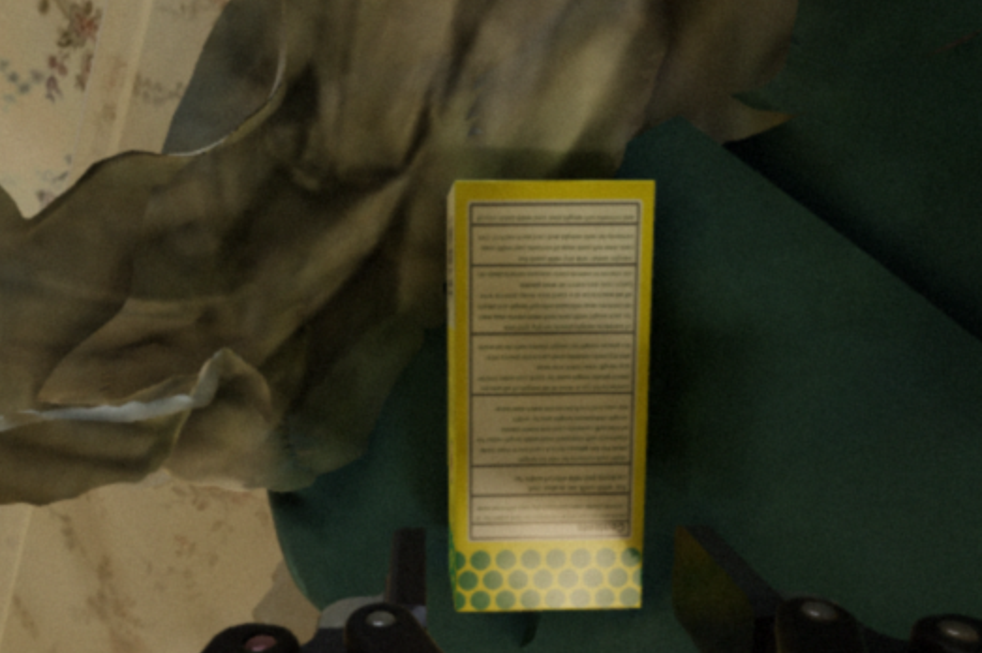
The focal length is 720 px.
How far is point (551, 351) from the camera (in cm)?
16.6
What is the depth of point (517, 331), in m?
0.17
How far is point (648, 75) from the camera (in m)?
0.18
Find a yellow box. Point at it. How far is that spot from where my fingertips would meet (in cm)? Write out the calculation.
Where the fingertips would meet: pixel (545, 559), depth ≈ 16.7 cm
Yellow box: pixel (543, 428), depth ≈ 16.8 cm
Forward = object depth - fingertip depth = 16.8 - 16.7 = 0.1 cm
Right of the fingertips ≈ 0.0 cm
Down from the fingertips ≈ -3.0 cm
Straight-line distance = √(forward² + right² + down²) = √(0.1² + 0.0² + (-3.0)²) = 3.0 cm
